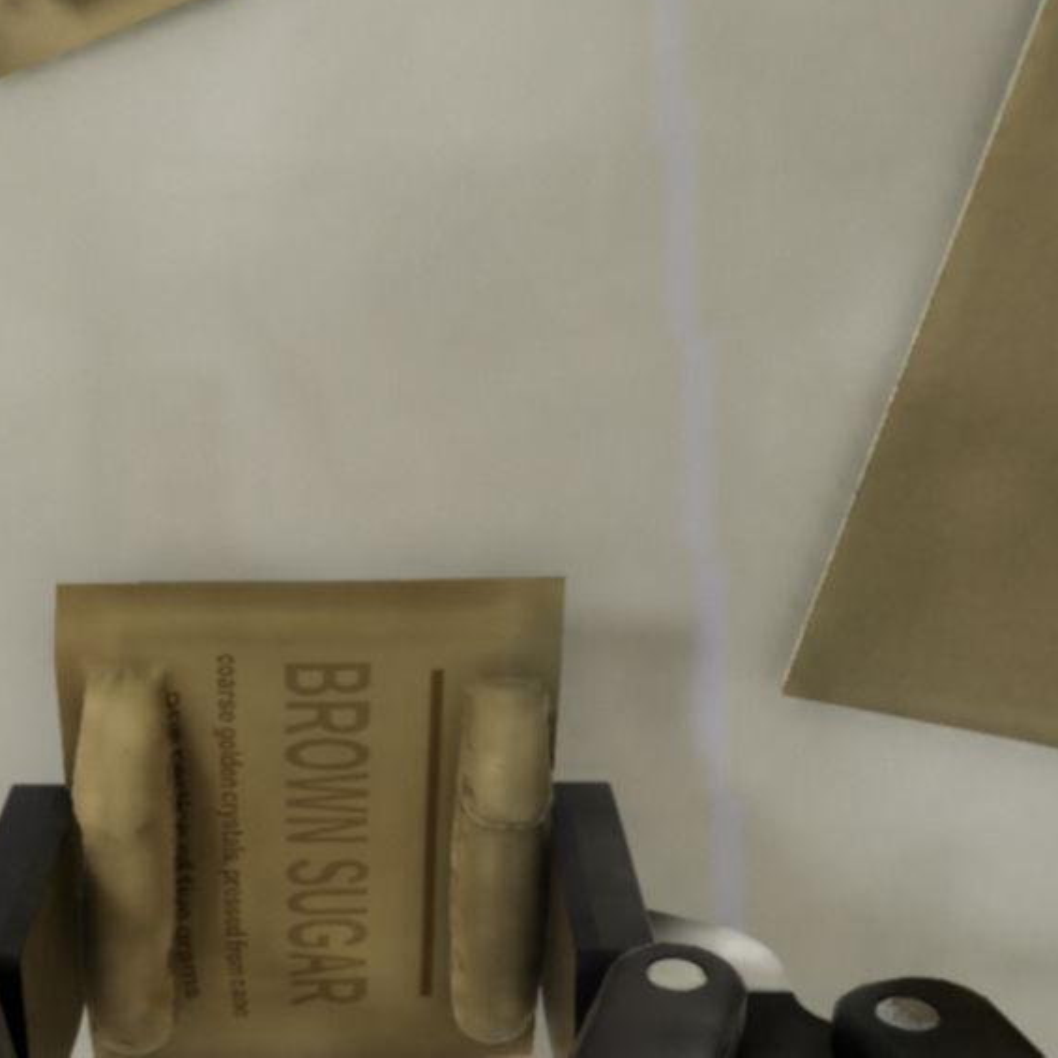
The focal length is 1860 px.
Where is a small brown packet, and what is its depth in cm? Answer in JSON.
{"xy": [238, 781], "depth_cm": 19.6}
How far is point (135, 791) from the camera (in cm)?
18.5
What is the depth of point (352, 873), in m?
0.20
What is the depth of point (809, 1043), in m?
0.16
